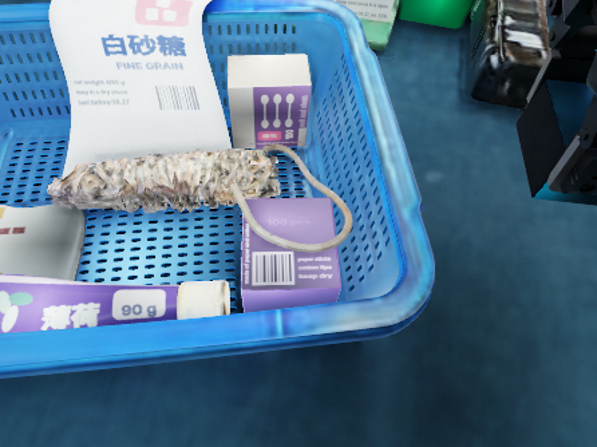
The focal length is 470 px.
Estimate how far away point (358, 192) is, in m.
0.33
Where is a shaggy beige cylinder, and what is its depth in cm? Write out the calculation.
Position in the image: (121, 181)
Opposite edges: (49, 195), (278, 171)
Size in pixels = √((278 - 49)² + (195 - 171)²) = 230 px
Physical size ≈ 17.2 cm
Depth = focal length × physical size / size in pixels = 470 × 17.2 / 230 = 35.1 cm
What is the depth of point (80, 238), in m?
0.35
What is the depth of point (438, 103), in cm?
46.8
